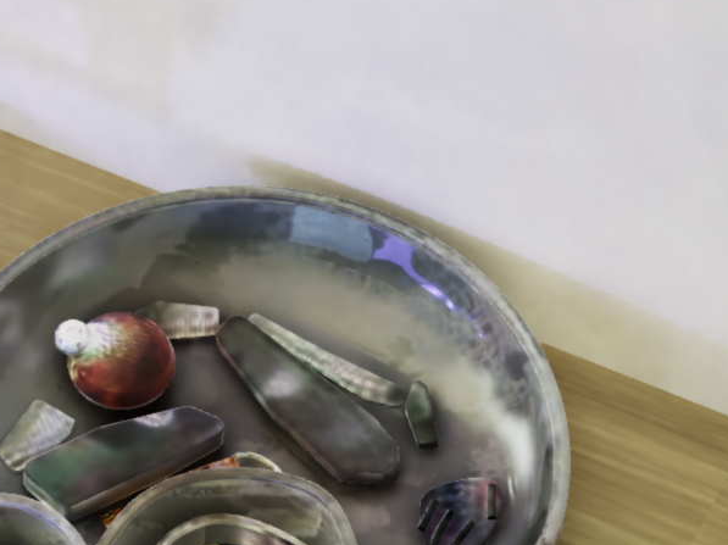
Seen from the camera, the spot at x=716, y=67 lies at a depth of 4 ft.
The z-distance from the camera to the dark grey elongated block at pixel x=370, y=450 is 5 ft.
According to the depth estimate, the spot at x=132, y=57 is 5 ft from the camera.
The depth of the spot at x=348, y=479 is 5 ft.
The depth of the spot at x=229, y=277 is 5 ft.
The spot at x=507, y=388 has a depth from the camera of 5 ft.
